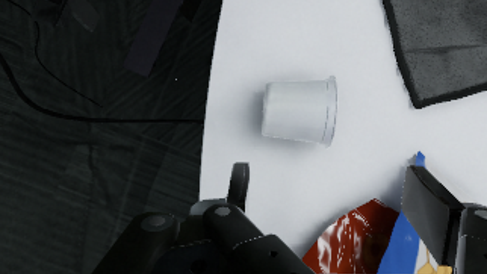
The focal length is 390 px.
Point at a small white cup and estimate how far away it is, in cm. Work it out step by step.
Position in the image: (309, 106)
Edges: (263, 107), (336, 112)
Size in the image = √((336 - 263)² + (112 - 107)²) = 73 px
Physical size ≈ 4.7 cm
Distance = focal length × physical size / size in the image = 390 × 4.7 / 73 = 25.1 cm
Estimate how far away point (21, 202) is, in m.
0.92
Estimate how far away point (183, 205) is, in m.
0.98
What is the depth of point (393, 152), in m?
0.30
